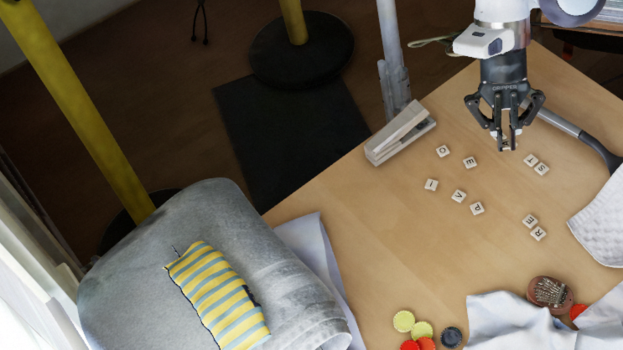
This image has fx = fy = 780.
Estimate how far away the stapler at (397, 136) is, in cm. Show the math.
True size ≈ 13.3 cm
Endpoints: (370, 161), (427, 110)
Apparent size = √((427 - 370)² + (161 - 110)²) = 76 px
Depth = focal length · true size / apparent size = 780 · 13.3 / 76 = 136.5 cm
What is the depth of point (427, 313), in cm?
117.5
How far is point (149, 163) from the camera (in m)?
2.325
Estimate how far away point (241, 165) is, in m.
2.295
